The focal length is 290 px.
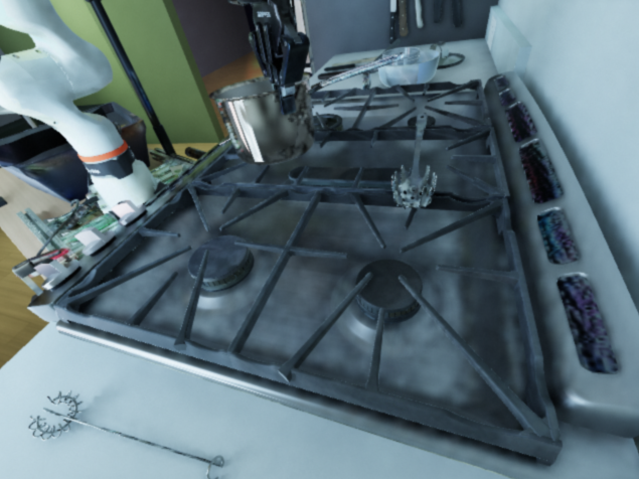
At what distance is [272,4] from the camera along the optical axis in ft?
1.03

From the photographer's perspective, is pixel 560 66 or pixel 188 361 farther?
pixel 560 66

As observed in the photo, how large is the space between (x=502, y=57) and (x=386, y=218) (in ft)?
2.23

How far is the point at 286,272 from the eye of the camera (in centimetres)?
43.2

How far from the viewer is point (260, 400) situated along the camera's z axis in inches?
10.81

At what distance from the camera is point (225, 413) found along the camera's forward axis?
0.888ft

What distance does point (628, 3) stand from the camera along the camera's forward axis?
31.3 centimetres

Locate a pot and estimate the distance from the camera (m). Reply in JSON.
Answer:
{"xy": [294, 131], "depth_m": 0.440}

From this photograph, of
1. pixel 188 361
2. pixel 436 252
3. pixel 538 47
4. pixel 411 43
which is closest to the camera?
pixel 188 361

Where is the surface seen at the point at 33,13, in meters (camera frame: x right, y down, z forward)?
(-0.549, -0.433, 0.554)

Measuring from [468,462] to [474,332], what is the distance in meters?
0.13

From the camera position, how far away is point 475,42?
112.1 cm

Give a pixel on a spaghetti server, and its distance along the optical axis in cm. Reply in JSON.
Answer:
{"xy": [410, 181], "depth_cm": 40.5}

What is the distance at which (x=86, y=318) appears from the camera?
0.34 metres

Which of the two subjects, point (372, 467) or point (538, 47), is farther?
point (538, 47)

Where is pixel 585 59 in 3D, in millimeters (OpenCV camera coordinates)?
(360, -243, 393)

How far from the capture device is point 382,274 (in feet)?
1.15

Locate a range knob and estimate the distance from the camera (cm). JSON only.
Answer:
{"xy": [53, 279], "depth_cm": 39.6}

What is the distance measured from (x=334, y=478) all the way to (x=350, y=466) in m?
0.01

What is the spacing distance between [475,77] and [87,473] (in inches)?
43.18
